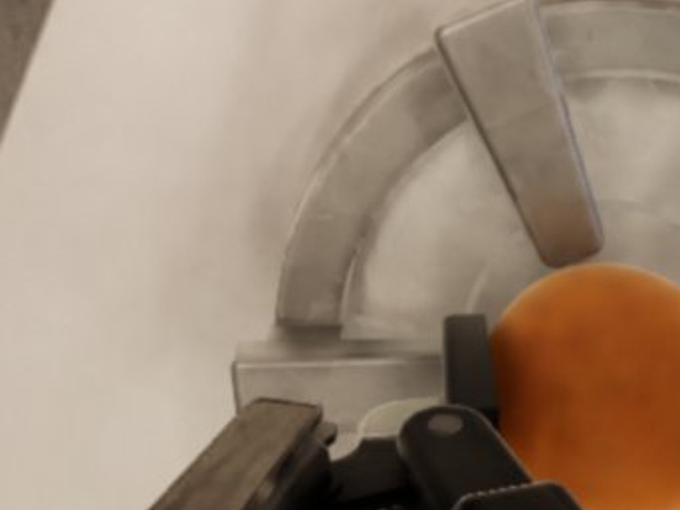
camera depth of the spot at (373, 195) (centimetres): 18.2
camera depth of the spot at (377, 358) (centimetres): 17.8
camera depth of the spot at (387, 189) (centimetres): 18.2
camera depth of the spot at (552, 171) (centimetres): 16.5
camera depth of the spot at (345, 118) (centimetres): 19.0
